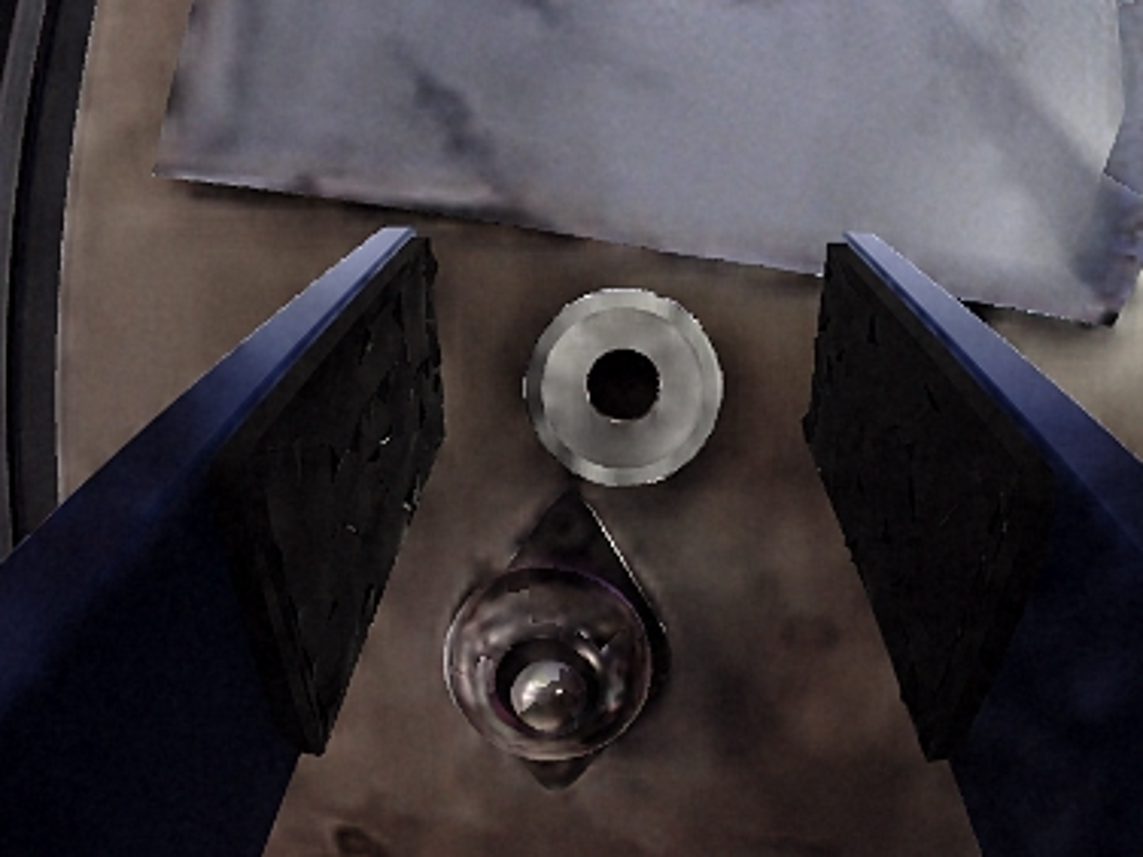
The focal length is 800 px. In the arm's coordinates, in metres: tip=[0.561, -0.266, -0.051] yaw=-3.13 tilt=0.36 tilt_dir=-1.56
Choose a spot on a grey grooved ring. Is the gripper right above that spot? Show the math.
Grey grooved ring: pixel (688, 396)
Spot straight below the gripper: (626, 339)
Offset right in the image ≈ 0.008 m
Offset up in the image ≈ -0.007 m
Image right, in the arm's axes = (cos(yaw), sin(yaw)) = (cos(-3.13), sin(-3.13)) = (-1.000, -0.012)
Image up, in the arm's axes = (-sin(yaw), cos(yaw)) = (0.012, -1.000)
Move = offset right × image right + offset up × image up = 0.008 × (-1.000, -0.012) + (-0.007) × (0.012, -1.000) = (-0.008, 0.007) m
New position = tip + move = (0.561, -0.266) + (-0.008, 0.007) = (0.553, -0.259) m
Distance to move = √((-0.008)² + 0.007²) = 0.011 m
Lined up (within 0.02 m)? 0.011 < 0.02, so yes
